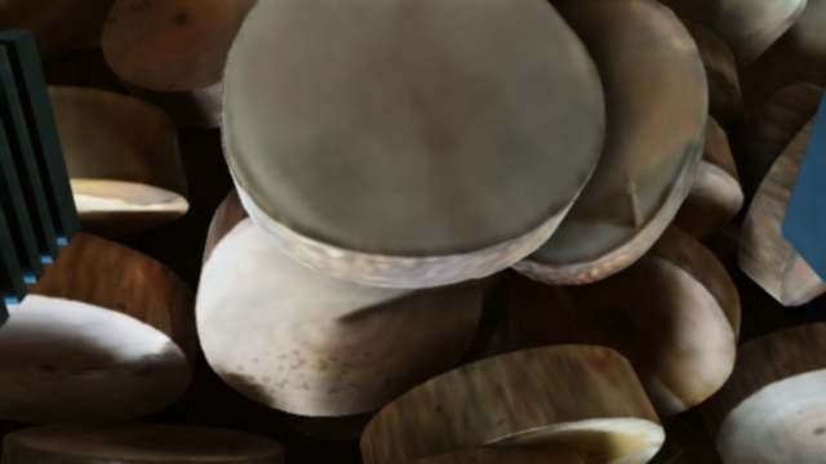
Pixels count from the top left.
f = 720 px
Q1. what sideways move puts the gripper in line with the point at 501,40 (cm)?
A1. 1.7 cm to the right

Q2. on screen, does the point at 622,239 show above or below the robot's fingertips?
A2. below

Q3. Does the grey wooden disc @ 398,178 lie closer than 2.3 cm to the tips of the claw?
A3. no

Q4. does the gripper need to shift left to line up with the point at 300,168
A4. yes

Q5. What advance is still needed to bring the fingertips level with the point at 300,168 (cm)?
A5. 4.7 cm

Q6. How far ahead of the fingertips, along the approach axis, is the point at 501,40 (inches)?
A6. 2.9 in

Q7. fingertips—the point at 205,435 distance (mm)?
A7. 157 mm

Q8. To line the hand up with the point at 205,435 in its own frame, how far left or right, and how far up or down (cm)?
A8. 6.2 cm to the left, then 12.3 cm down

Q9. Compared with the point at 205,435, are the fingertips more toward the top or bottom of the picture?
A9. top

